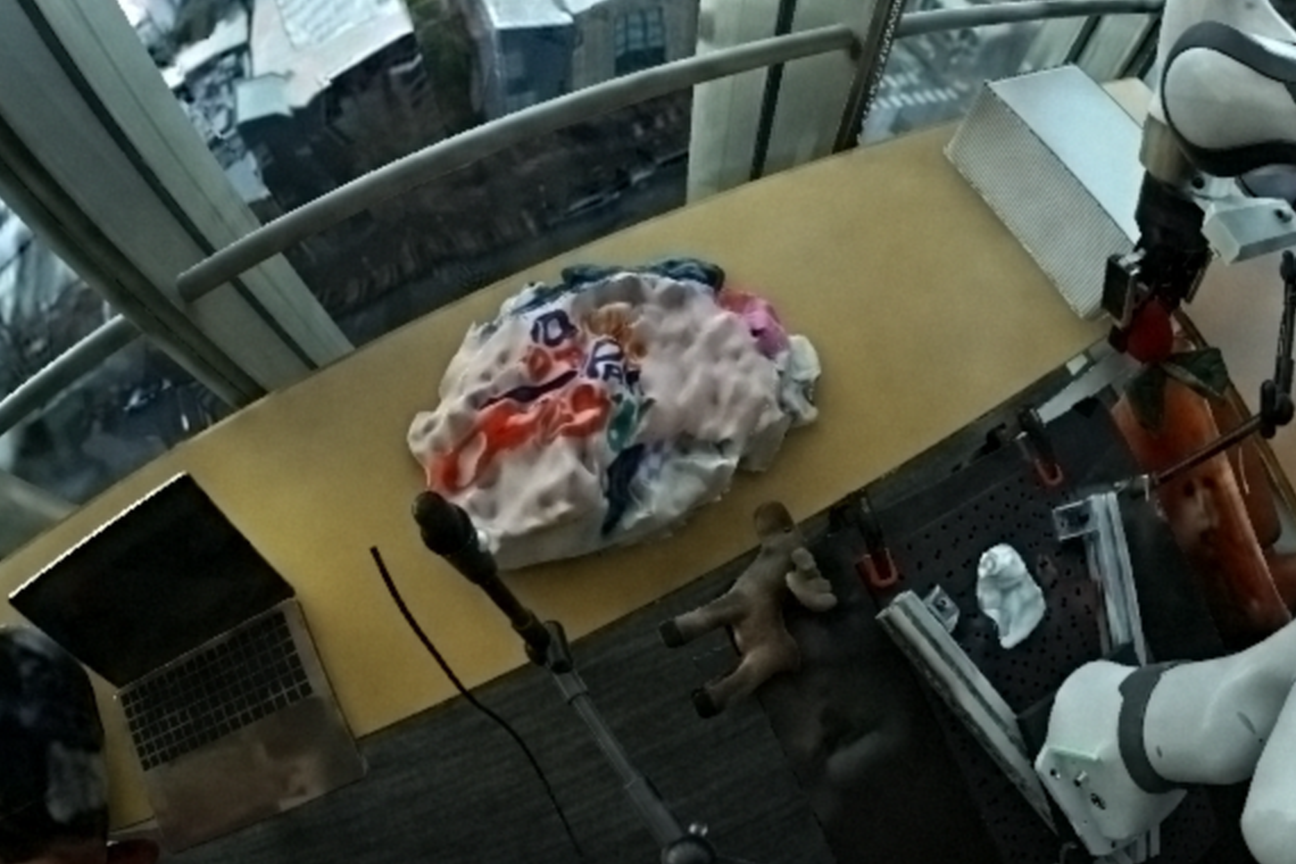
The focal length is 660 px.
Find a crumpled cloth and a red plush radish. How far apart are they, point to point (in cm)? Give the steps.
Crumpled cloth: at (644, 499), depth ≈ 65.4 cm
Red plush radish: at (1142, 346), depth ≈ 50.4 cm
Gap in the image plane ≈ 48.6 cm
Depth gap = 65.4 - 50.4 = 15.0 cm
Straight-line distance = √(gap in the image plane² + depth gap²) = √(48.6² + 15.0²) = 50.9 cm
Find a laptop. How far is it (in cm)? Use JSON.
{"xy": [183, 621], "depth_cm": 59.2}
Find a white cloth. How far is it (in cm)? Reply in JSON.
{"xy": [999, 603], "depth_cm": 66.4}
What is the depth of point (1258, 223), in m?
0.353
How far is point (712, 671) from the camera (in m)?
1.328
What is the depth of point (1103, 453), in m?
0.758
